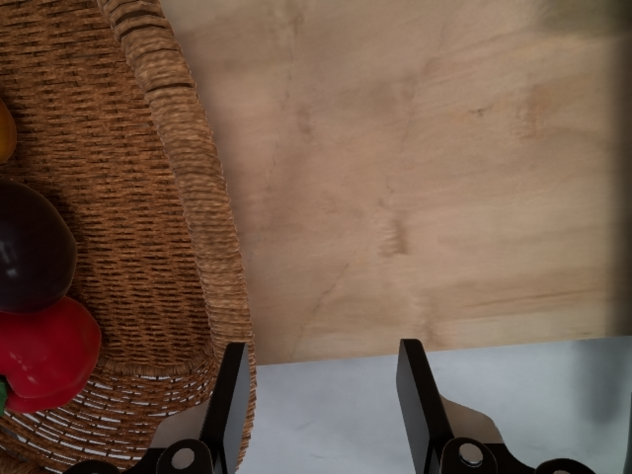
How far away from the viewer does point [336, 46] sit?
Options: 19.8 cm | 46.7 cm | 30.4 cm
19.8 cm
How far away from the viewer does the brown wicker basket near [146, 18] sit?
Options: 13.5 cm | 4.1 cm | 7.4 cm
13.5 cm
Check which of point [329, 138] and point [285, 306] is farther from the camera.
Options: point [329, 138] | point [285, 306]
point [285, 306]
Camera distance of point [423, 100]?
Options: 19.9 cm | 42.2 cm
19.9 cm
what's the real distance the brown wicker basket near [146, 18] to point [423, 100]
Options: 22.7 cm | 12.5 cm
12.5 cm
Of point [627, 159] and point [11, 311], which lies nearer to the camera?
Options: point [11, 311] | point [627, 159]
point [627, 159]
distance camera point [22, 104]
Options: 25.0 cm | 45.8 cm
25.0 cm
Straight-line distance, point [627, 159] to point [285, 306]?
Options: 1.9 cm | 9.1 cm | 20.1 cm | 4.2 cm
20.1 cm
